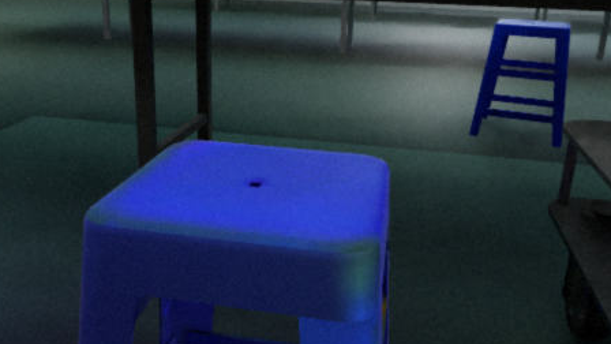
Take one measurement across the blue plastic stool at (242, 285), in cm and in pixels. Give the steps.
True span ≈ 29.1 cm
Edges: (80, 284), (388, 286)
Span in the image = √((388 - 80)² + (286 - 284)²) = 308 px
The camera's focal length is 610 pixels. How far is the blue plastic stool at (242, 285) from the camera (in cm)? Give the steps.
Distance from the camera = focal length × true span / span in the image = 610 × 29.1 / 308 = 57.6 cm
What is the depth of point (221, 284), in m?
0.554
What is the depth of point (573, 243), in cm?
102.2
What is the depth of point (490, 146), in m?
2.422
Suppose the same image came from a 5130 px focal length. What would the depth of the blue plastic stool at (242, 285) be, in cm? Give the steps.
Distance from the camera = focal length × true span / span in the image = 5130 × 29.1 / 308 = 484.7 cm
